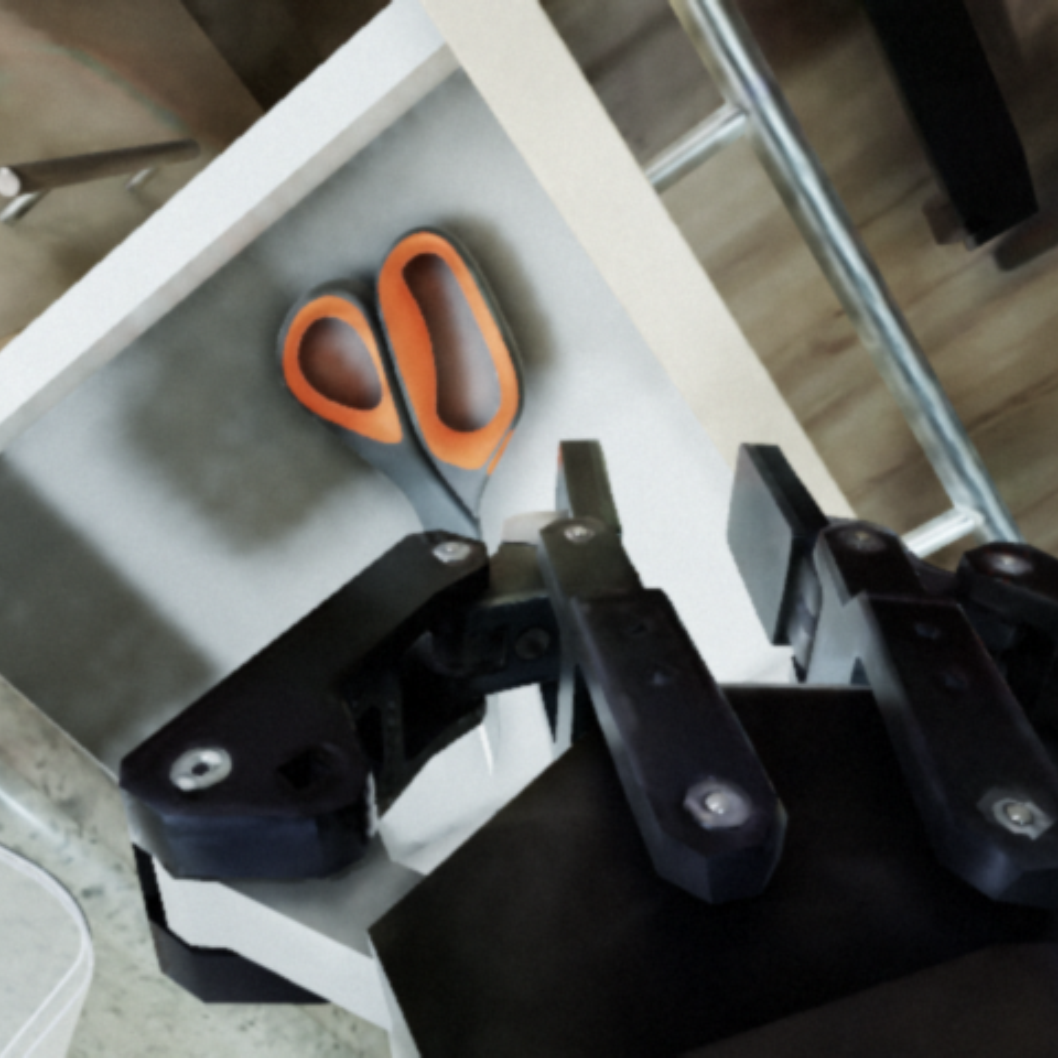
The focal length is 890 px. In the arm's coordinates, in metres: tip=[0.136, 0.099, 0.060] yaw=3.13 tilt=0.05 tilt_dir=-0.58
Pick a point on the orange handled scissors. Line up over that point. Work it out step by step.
Orange handled scissors: at (424, 463)
Going straight down, the gripper lands at: (615, 333)
Gap right in the image ≈ -0.061 m
Gap up in the image ≈ -0.043 m
Image right, in the arm's axes = (cos(yaw), sin(yaw)) = (cos(3.13), sin(3.13)) = (-1.000, 0.012)
Image up, in the arm's axes = (-sin(yaw), cos(yaw)) = (-0.012, -1.000)
Move = gap right × image right + gap up × image up = -0.061 × (-1.000, 0.012) + (-0.043) × (-0.012, -1.000) = (0.062, 0.042) m
Goal = tip + move = (0.136, 0.099) + (0.062, 0.042) = (0.198, 0.141) m
Distance to move = √(0.062² + 0.042²) = 0.075 m
Lined up before moving (within 0.02 m)? 0.075 ≥ 0.02, so no
